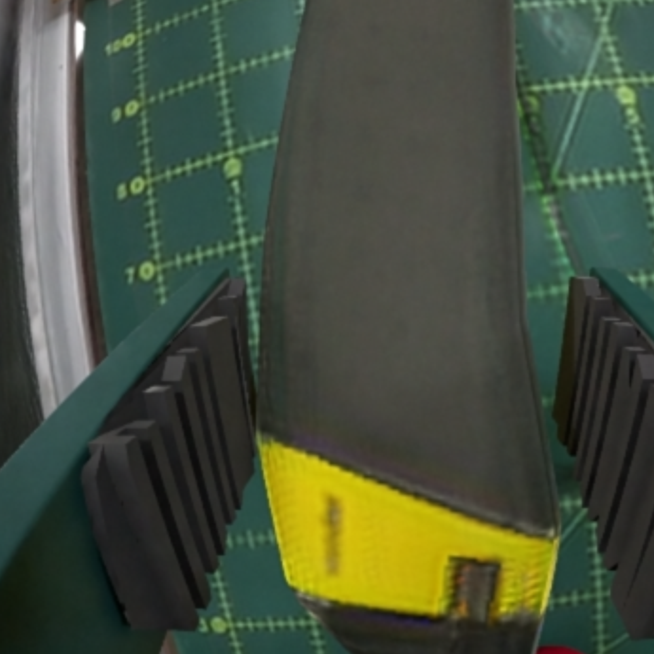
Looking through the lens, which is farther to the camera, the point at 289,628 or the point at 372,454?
the point at 289,628

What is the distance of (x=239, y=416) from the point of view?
0.07 m

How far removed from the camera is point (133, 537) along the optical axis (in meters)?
0.04

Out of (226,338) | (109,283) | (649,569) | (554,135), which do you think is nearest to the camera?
(649,569)

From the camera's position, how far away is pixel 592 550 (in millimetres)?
121

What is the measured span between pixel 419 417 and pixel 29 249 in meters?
0.15

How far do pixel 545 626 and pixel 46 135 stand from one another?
20.5 cm

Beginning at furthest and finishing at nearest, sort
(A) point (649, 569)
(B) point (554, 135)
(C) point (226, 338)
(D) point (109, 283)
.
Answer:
(D) point (109, 283) → (B) point (554, 135) → (C) point (226, 338) → (A) point (649, 569)

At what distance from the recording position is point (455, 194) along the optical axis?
0.228ft

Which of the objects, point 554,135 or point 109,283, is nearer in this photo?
point 554,135

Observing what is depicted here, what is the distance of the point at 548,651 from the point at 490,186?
0.12 m

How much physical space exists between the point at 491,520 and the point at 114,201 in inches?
5.39

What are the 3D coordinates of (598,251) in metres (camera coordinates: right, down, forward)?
(0.062, -0.020, 0.124)

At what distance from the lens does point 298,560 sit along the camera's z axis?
76 mm

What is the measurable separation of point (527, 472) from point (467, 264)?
27 mm

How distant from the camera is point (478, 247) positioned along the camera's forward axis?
6.9cm

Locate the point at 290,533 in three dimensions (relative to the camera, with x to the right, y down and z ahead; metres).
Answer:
(-0.005, 0.029, 0.076)

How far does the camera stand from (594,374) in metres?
0.06

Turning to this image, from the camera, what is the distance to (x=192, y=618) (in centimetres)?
5.0

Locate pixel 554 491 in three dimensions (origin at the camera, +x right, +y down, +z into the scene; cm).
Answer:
(2.9, 2.1, 6.8)

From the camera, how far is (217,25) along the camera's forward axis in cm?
15.2

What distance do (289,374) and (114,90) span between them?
0.429 ft

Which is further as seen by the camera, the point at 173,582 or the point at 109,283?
the point at 109,283
